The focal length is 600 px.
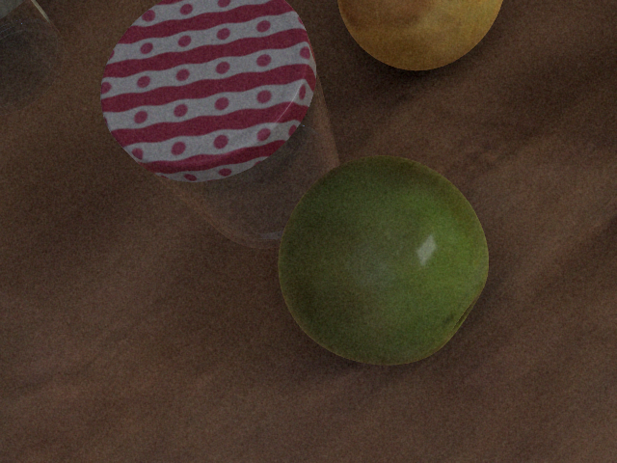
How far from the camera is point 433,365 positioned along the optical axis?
0.848 ft

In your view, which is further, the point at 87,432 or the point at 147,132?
the point at 87,432

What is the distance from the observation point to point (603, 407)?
9.37 inches

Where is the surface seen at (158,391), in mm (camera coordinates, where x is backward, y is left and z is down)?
(-282, 71, 75)

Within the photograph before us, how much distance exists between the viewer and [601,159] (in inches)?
10.87

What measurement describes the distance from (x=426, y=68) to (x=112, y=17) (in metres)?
0.21

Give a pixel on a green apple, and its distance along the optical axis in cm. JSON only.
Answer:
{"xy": [379, 218], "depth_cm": 20.0}

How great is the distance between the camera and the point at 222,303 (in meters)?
0.29

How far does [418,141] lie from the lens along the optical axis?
0.986 ft

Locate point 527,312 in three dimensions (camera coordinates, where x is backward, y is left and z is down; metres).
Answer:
(-0.258, -0.095, 0.035)

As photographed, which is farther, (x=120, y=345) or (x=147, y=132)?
(x=120, y=345)

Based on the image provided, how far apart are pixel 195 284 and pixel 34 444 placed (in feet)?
0.35

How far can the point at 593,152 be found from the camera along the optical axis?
10.95 inches

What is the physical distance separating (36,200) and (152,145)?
0.16 m

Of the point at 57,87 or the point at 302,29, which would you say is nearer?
the point at 302,29

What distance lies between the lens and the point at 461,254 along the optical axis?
0.667 ft

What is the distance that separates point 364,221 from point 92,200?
0.628 ft

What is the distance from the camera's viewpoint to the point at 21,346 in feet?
1.01
